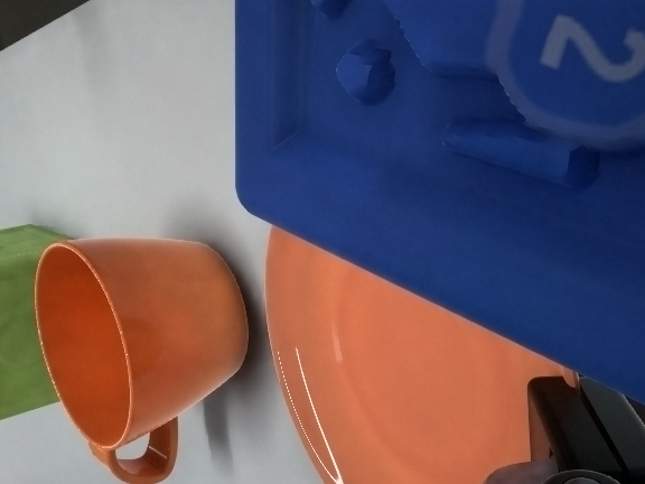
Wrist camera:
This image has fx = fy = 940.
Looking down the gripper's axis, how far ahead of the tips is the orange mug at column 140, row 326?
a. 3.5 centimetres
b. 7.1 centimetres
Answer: b
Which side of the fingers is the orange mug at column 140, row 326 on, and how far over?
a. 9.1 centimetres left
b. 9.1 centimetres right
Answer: a
